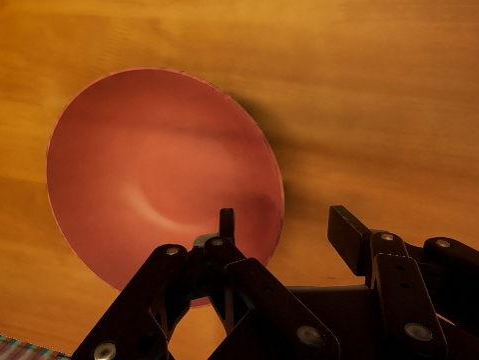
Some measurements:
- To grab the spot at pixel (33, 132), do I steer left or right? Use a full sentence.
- Aligning the TCP with the spot at pixel (33, 132) requires a shift to the left.
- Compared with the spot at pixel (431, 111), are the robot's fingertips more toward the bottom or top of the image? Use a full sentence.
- The robot's fingertips are closer to the bottom edge than the spot at pixel (431, 111).
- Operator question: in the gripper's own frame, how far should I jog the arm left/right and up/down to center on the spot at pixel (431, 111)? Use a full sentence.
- The in-plane displacement from the gripper axis to the spot at pixel (431, 111) amounts to 11.2 cm right and 6.0 cm up.
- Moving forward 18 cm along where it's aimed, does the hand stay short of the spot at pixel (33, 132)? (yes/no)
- No
